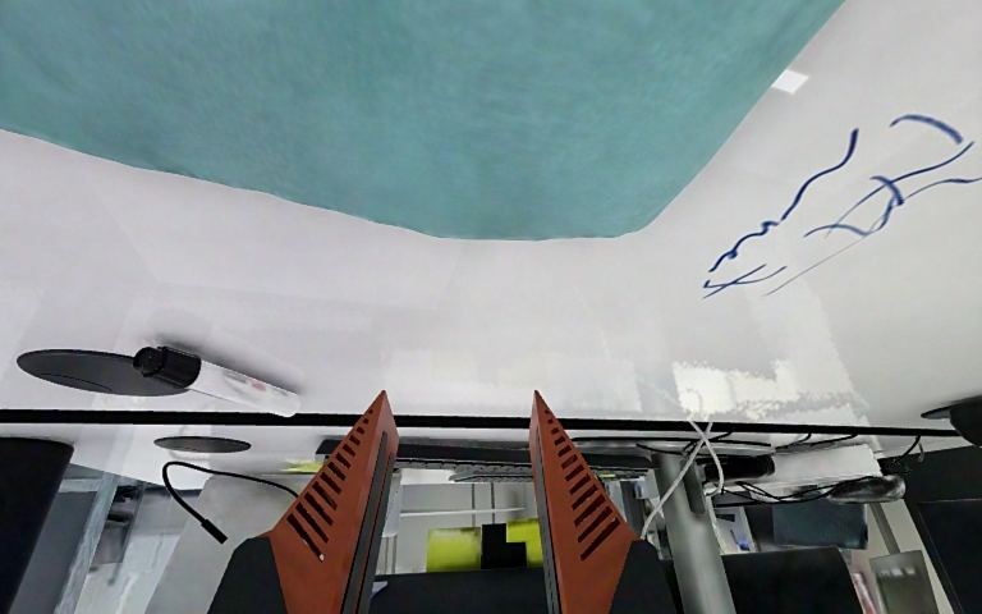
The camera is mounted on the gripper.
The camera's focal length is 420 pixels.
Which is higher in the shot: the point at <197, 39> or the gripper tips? The point at <197, 39>.
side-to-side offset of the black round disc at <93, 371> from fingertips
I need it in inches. 9.5 to the left
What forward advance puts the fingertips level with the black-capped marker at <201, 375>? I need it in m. 0.089
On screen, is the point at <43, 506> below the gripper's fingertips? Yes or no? Yes.
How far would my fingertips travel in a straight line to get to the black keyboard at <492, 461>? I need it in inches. 15.6
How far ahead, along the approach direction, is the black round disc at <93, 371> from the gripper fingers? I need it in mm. 100
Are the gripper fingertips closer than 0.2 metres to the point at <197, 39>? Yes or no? Yes.
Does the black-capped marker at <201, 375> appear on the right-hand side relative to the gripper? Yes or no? No.
